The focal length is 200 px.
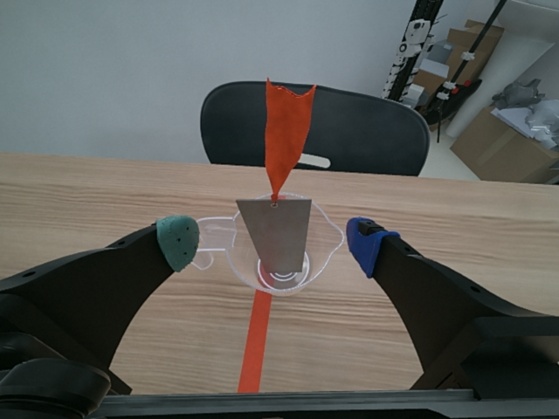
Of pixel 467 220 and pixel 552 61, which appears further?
pixel 552 61

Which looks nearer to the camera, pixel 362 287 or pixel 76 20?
pixel 362 287

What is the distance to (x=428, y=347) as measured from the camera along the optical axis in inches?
2.88

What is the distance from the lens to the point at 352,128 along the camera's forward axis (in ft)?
1.23

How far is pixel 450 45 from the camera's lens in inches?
47.52

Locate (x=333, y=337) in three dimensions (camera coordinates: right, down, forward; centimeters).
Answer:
(5.9, 13.2, 19.8)

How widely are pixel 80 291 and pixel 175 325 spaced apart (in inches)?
7.02

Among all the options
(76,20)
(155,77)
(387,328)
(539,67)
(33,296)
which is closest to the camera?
(33,296)

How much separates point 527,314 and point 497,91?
1.83m

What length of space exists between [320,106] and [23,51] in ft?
2.80

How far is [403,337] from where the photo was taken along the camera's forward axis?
19.1cm

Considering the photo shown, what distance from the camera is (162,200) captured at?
0.31 m

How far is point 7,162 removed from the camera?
37.8 centimetres

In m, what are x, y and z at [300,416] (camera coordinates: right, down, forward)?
(0.002, 0.017, 0.016)

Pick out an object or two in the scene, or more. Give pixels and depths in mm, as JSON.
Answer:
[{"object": "grey metal plate", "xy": [284, 250], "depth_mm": 173}, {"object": "orange tape", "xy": [250, 370], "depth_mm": 191}]

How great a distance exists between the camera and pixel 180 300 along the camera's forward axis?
232 millimetres

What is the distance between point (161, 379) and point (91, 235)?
0.678 ft

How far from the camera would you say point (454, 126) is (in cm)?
135.3
